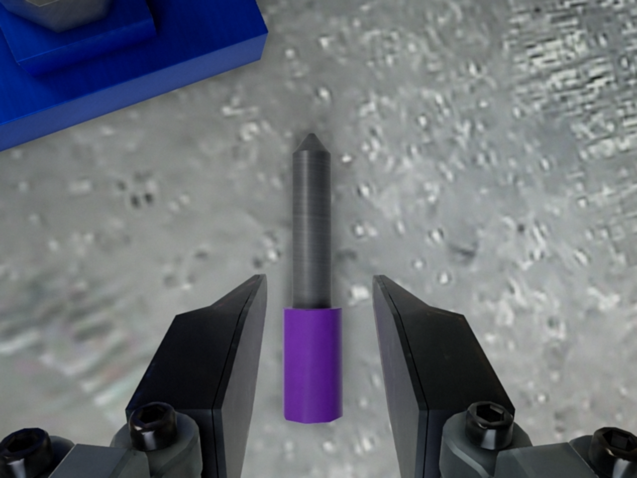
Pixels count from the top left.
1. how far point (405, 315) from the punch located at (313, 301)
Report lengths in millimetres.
The direct distance between point (405, 315) and the punch located at (313, 301) works out to 64 mm.
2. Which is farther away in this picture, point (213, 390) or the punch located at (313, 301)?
Checking point (213, 390) against the punch located at (313, 301), the farther from the camera turns out to be the punch located at (313, 301).
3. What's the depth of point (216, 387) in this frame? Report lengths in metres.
Point (216, 387) lies at roughly 0.072 m from the camera.
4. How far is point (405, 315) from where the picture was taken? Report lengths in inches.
Along the camera's viewing axis, point (405, 315) is 3.6 in out.
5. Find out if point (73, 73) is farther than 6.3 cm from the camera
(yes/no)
Yes
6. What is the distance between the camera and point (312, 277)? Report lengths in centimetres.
Point (312, 277) has a depth from the camera of 15.4 cm.
